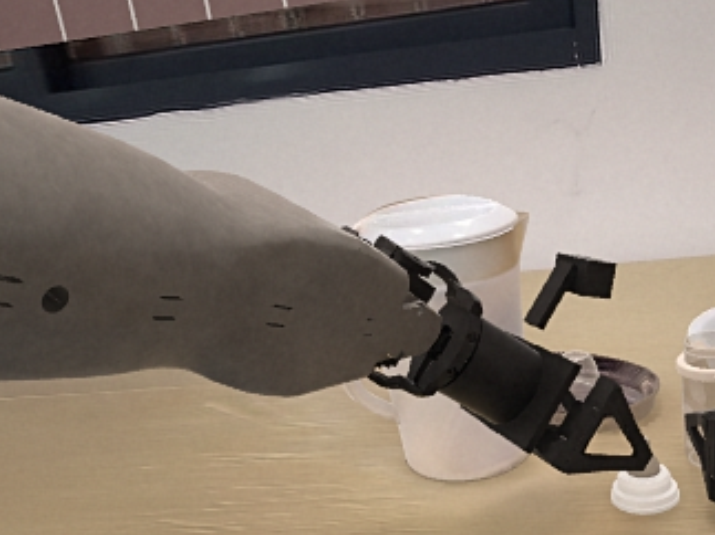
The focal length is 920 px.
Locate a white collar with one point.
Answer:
(665, 489)

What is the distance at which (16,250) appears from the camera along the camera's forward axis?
310 millimetres

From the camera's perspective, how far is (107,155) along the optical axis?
0.358 meters

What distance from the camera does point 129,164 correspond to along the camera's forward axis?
14.41 inches

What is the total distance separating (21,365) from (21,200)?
64mm

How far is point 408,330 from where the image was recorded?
1.730 feet

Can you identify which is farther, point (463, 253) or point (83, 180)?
point (463, 253)

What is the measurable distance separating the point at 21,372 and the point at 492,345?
0.311 m

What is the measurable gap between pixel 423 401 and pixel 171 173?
15.48 inches

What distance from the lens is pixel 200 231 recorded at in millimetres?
385

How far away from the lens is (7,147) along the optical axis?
0.317 m

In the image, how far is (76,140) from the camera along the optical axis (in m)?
0.349

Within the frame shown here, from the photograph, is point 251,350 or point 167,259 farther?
point 251,350

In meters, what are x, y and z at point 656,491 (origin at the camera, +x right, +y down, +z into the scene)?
(0.221, 0.165, 0.649)

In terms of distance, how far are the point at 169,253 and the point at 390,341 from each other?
7.23 inches

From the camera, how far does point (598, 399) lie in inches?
22.53

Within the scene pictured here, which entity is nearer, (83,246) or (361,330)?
(83,246)

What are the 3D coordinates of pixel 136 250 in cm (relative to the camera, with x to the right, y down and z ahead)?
(-8.2, -0.5, 35.1)
